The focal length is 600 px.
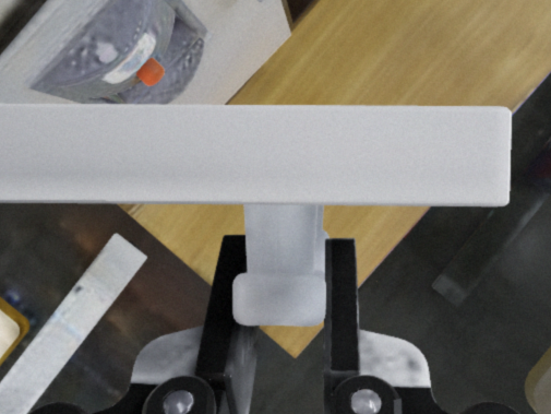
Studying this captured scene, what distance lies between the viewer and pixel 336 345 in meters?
0.109

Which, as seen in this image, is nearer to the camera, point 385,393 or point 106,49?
point 385,393

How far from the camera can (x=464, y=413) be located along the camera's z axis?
9.3cm

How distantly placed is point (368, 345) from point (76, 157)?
0.073 meters

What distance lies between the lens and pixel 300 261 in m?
0.111

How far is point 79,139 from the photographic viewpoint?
56 mm

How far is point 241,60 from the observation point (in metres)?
0.747

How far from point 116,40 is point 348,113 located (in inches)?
14.71

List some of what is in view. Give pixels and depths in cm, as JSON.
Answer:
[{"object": "fridge door", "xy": [422, 142], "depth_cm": 5.3}]

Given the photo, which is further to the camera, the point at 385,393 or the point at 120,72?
the point at 120,72

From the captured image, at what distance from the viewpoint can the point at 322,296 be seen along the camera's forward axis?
111 mm

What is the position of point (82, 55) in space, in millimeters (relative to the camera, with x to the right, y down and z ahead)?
(-123, -97, 400)

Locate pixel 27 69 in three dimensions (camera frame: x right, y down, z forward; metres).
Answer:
(-0.151, -0.084, 0.385)

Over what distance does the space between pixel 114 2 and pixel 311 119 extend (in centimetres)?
37.7

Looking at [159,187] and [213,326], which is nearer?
[159,187]

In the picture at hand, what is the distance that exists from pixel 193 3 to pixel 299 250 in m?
0.432

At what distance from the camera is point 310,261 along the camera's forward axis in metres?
0.113

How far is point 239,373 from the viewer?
0.111 m
